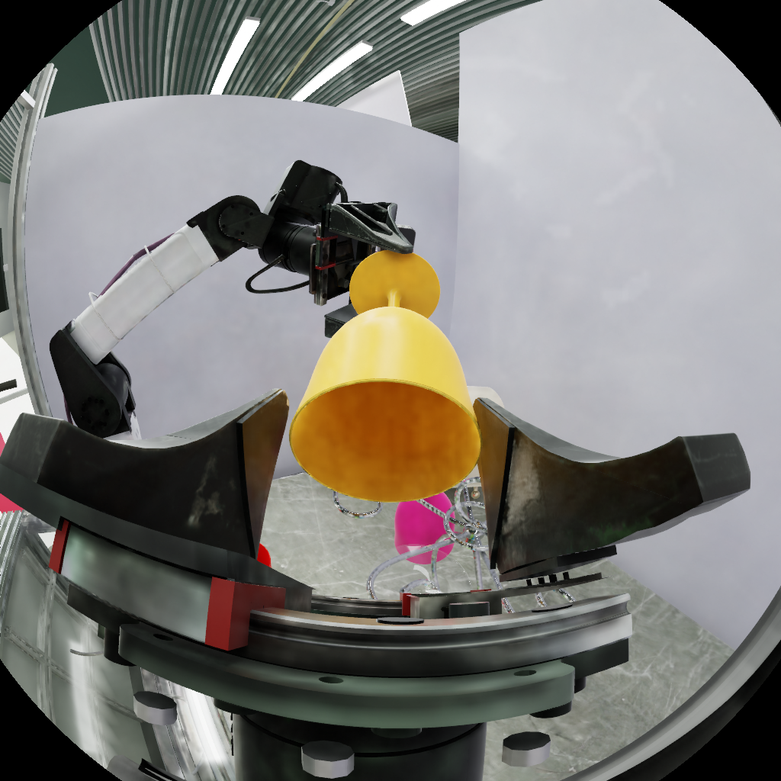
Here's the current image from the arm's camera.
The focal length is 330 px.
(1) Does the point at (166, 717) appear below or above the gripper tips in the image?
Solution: Below
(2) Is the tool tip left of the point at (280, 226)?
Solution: No
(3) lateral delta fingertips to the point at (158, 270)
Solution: Left: 23.4 cm
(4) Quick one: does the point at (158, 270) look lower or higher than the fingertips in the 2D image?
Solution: Higher
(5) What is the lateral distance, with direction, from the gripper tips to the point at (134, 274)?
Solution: Left: 25.7 cm
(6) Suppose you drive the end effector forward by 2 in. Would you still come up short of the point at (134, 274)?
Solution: Yes
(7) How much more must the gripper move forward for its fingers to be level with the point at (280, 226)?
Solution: 25.3 cm
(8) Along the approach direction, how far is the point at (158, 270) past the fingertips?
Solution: 15.8 cm
